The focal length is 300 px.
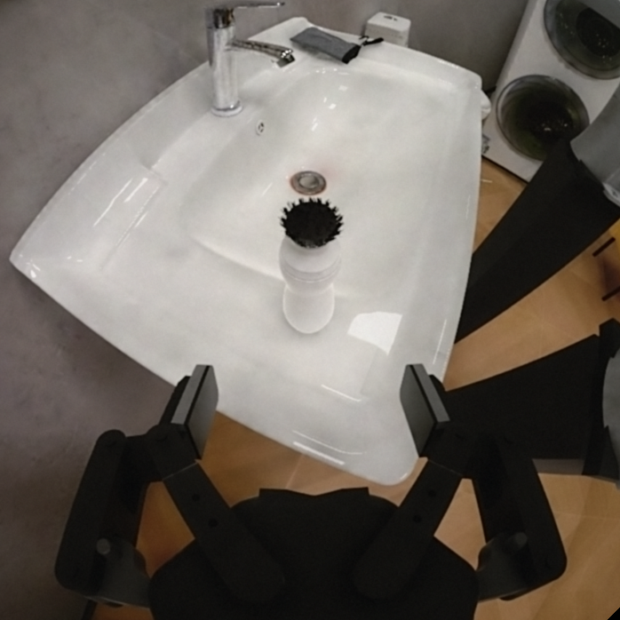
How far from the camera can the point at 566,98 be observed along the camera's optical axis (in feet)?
2.784

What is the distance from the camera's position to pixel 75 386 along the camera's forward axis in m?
0.436

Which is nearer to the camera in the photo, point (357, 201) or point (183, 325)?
point (183, 325)

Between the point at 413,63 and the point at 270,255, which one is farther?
the point at 413,63

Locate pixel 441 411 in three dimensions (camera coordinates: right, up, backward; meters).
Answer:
(0.048, -0.038, -0.101)

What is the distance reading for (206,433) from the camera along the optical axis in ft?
0.373

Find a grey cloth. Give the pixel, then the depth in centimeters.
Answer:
(352,50), 49.9 centimeters

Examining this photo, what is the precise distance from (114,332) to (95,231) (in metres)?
0.166

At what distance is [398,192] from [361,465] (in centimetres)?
38.6

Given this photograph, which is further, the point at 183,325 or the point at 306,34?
the point at 306,34

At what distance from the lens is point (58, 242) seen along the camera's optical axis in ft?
0.883

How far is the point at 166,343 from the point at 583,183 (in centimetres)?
62.9

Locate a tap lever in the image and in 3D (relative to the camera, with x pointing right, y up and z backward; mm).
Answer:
[222,11], at (-111, 387, -246)

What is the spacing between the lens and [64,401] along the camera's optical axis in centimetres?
41.2

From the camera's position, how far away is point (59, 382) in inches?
15.35

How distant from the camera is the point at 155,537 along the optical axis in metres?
0.768

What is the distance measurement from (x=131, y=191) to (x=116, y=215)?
0.039 m

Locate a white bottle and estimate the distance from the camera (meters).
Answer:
(317, 309), 0.231 meters

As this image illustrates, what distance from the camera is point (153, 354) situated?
232 millimetres

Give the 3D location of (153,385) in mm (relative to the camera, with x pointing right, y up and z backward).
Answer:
(-420, -207, -728)
